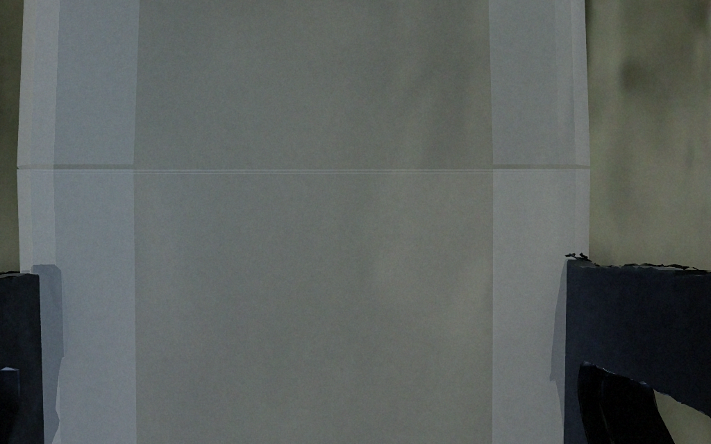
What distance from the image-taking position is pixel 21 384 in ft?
0.25

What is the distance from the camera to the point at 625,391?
7.6 centimetres

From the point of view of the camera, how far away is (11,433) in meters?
0.07

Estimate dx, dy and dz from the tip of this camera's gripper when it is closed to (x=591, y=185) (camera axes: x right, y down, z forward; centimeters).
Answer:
(3.8, -1.6, 1.4)

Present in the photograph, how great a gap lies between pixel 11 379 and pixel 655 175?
0.273 feet

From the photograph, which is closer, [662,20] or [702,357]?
[702,357]

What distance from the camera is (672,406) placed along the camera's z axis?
104mm

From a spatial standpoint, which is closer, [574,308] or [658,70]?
[574,308]

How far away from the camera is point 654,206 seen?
10.3 cm

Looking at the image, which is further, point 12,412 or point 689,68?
point 689,68

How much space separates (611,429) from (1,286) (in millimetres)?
61

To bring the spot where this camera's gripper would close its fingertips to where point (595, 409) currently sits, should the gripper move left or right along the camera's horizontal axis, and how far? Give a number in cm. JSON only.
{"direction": "right", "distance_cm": 3.0}

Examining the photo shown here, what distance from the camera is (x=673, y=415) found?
0.10 meters

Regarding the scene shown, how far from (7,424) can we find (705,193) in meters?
0.09

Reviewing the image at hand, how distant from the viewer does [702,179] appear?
10.3 cm

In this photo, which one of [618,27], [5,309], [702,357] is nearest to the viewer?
[702,357]

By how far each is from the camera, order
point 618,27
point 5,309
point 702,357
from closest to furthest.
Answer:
point 702,357 < point 5,309 < point 618,27

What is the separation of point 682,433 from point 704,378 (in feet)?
0.20

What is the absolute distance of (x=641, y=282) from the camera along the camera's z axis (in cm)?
6.1

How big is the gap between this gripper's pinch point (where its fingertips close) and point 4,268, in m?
0.04

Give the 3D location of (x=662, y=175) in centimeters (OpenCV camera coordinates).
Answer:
(4.2, -0.6, 10.3)

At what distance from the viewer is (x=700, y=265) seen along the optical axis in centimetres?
10.3

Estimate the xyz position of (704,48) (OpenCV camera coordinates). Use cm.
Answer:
(4.7, -2.3, 10.2)

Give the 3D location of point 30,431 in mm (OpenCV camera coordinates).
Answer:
(-34, 22, 79)

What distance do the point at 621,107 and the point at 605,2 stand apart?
0.56 inches
